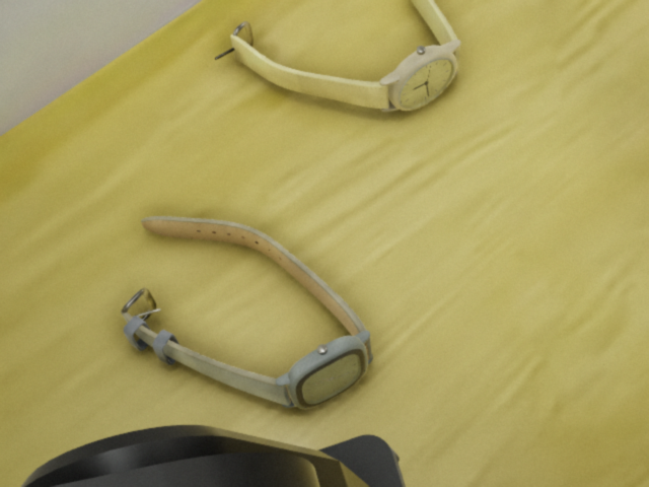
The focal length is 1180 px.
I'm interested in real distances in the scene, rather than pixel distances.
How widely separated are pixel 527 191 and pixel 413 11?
98mm

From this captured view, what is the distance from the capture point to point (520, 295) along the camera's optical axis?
1.510 ft

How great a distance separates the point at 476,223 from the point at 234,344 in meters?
0.108

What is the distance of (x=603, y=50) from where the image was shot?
50.2 cm

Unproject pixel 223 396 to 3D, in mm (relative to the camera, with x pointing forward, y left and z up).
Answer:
(450, 38, -58)

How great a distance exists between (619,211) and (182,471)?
13.42 inches

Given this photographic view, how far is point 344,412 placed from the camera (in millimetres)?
445

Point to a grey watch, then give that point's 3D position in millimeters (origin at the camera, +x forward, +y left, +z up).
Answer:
[338, 374], at (431, -5, -48)

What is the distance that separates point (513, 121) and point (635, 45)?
65mm

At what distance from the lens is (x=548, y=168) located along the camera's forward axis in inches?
18.95

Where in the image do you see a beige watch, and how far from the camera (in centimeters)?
[429,69], 47.3 centimeters

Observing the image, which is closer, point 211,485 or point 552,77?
point 211,485

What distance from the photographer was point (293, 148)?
490 mm

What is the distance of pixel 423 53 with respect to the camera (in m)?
0.468

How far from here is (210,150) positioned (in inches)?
19.36

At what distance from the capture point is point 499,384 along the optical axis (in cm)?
44.7

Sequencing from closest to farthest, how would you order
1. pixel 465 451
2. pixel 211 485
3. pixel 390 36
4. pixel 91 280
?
pixel 211 485 → pixel 465 451 → pixel 91 280 → pixel 390 36

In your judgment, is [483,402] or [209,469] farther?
[483,402]

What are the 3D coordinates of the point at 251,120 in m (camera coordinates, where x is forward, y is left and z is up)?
(0.497, 0.031, 0.052)
